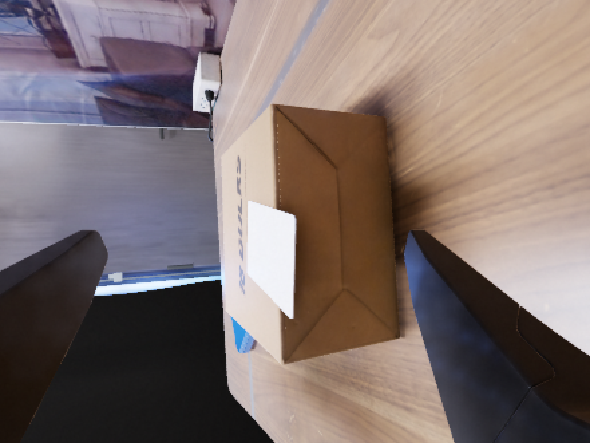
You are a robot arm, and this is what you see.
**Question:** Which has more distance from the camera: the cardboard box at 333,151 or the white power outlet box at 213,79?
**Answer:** the white power outlet box

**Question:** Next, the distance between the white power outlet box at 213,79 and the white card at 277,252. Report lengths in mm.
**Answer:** 671 mm

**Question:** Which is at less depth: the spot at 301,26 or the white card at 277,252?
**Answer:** the white card at 277,252

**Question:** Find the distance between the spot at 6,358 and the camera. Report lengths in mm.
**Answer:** 75 mm

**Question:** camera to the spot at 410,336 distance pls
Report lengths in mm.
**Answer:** 225 mm

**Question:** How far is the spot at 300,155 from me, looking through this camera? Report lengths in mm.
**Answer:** 208 mm

